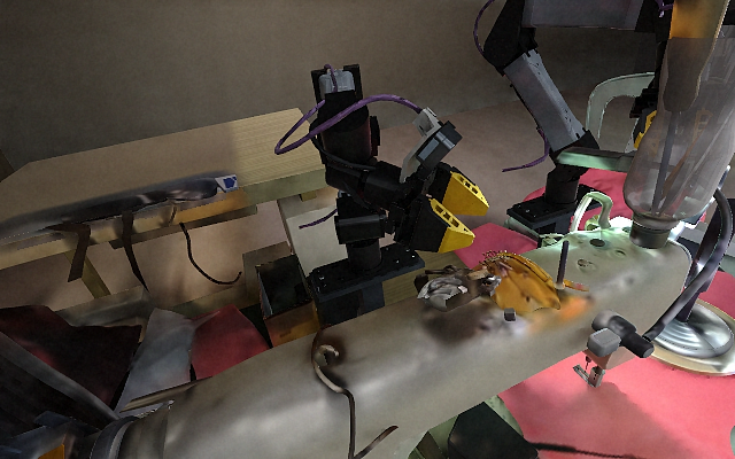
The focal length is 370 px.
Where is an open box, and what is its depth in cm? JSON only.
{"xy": [285, 317], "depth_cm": 82.3}
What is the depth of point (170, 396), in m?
0.501
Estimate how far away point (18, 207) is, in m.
1.050
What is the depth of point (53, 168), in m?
1.347
